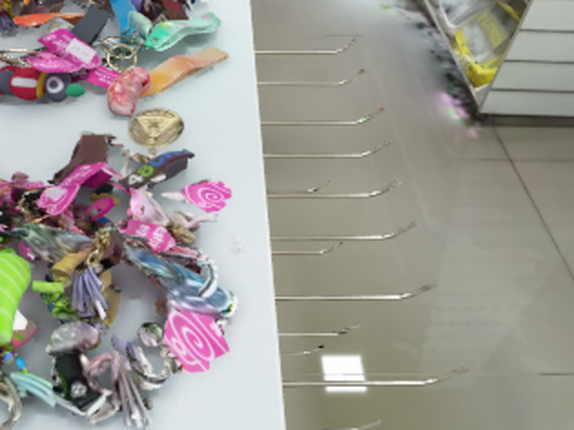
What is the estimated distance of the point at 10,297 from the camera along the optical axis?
0.301 m

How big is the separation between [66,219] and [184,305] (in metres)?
0.083

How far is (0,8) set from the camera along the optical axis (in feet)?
1.848

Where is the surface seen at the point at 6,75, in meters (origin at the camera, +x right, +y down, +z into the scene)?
(-0.213, -0.105, 0.480)

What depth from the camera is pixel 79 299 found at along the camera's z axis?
314mm

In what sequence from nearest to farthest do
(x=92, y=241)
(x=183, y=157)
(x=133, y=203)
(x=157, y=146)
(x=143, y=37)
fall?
1. (x=92, y=241)
2. (x=133, y=203)
3. (x=183, y=157)
4. (x=157, y=146)
5. (x=143, y=37)

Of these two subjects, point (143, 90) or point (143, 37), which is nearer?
point (143, 90)

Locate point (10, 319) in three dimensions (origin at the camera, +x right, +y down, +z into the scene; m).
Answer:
(-0.131, 0.049, 0.298)

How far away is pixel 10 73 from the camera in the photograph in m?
0.481

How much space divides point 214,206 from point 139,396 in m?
0.150

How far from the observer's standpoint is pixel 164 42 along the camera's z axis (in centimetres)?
54.3

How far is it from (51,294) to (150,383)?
6.8 centimetres

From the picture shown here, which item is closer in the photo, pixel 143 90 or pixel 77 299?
pixel 77 299

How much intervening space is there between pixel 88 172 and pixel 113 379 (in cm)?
12.7

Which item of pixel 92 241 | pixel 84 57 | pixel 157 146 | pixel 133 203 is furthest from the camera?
pixel 84 57

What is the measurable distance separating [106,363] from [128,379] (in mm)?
14

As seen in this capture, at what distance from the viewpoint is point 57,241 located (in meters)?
0.328

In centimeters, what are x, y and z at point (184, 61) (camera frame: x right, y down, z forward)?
(-8.5, -12.5, 53.3)

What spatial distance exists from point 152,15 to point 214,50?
77mm

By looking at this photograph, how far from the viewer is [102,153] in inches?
16.29

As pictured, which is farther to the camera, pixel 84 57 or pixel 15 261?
pixel 84 57

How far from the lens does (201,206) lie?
0.425 m

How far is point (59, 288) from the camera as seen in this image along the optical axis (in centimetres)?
31.7
